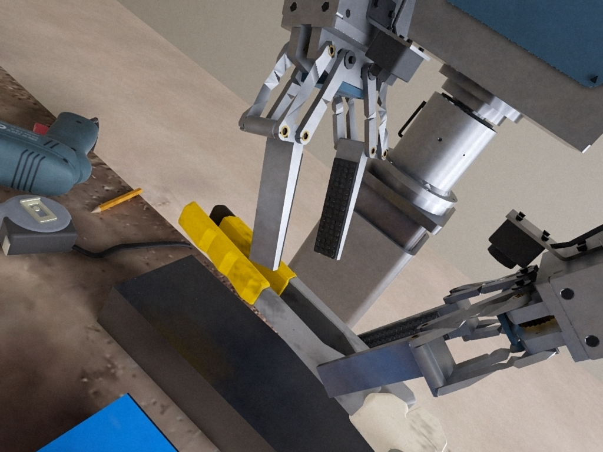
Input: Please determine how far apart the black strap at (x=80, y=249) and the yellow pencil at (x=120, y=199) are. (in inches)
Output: Roughly 4.2 inches.
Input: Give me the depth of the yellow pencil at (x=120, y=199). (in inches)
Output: Roughly 19.5 inches.
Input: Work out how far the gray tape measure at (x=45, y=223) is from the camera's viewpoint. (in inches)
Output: Roughly 15.0 inches.
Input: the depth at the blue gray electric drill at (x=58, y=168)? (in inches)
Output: Roughly 16.7 inches.
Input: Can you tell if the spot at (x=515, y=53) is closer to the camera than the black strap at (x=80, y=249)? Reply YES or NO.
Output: NO.
